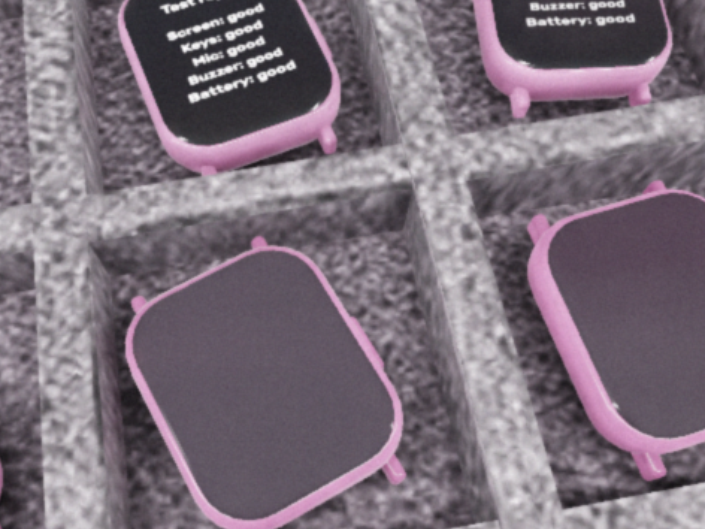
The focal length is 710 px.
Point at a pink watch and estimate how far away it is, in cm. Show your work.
Location: (290, 389)
Endpoints: (208, 270), (324, 502)
Size in pixels = √((324 − 208)² + (502 − 270)²) = 259 px
Physical size ≈ 4.4 cm
Distance = focal length × physical size / size in pixels = 710 × 4.4 / 259 = 12.1 cm
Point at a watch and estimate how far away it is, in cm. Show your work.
Location: (227, 66)
Endpoints: (143, 97), (325, 40)
Size in pixels = √((325 − 143)² + (97 − 40)²) = 191 px
Physical size ≈ 3.8 cm
Distance = focal length × physical size / size in pixels = 710 × 3.8 / 191 = 14.1 cm
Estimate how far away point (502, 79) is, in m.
0.145
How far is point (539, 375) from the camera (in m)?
0.134
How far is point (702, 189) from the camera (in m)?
0.147
